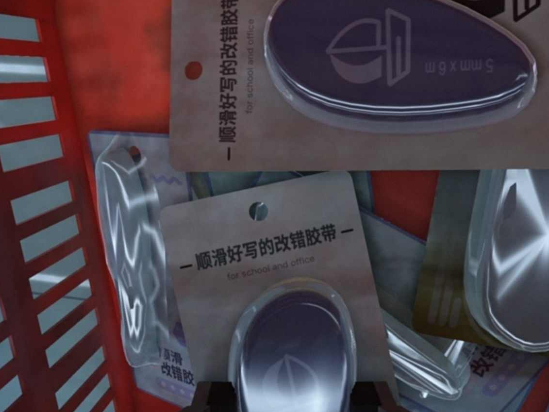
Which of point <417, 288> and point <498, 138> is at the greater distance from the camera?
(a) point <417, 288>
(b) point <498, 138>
(a)
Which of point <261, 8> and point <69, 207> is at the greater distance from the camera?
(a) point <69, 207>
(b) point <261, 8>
(a)
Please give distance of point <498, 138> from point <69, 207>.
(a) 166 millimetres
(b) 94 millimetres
(a)
